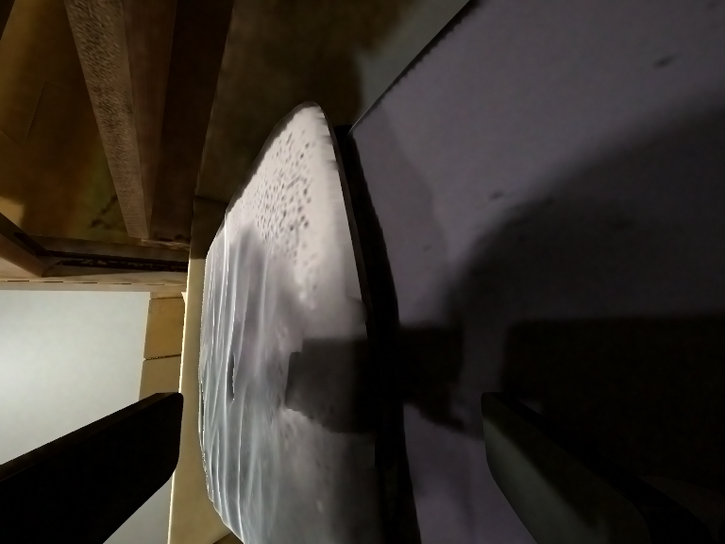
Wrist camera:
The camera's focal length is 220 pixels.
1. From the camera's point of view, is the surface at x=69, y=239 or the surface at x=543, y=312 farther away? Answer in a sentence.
Measured from the camera, the farther of the surface at x=543, y=312 and the surface at x=69, y=239 is the surface at x=69, y=239.
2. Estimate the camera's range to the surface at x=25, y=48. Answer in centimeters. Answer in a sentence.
As far as I can tell, the surface at x=25, y=48 is 31.2 cm from the camera.
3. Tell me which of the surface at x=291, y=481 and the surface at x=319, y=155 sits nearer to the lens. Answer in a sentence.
Measured from the camera, the closer of the surface at x=291, y=481 and the surface at x=319, y=155 is the surface at x=291, y=481.
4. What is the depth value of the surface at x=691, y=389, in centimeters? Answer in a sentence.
The surface at x=691, y=389 lies at roughly 4.9 cm from the camera.
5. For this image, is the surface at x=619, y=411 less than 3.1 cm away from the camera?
no
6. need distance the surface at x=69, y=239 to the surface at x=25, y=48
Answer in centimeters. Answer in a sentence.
The estimated distance from the surface at x=25, y=48 to the surface at x=69, y=239 is 29.5 cm.
